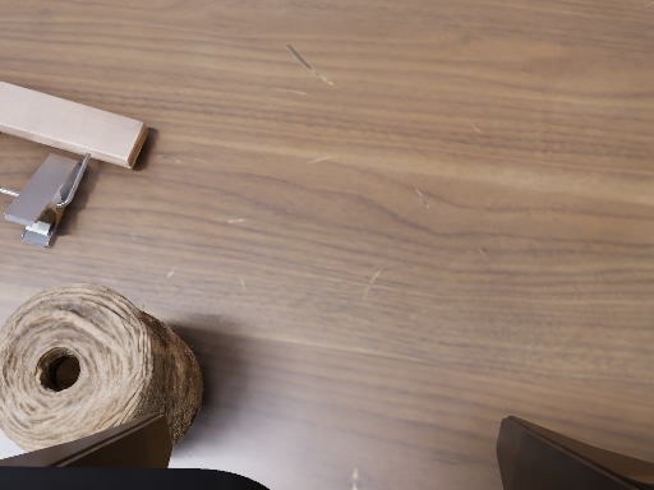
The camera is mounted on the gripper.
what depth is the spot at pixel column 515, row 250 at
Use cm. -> 40.0 centimetres.
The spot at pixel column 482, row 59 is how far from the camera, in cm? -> 43.2 centimetres.
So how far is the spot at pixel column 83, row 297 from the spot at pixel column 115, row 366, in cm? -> 3.1 centimetres.
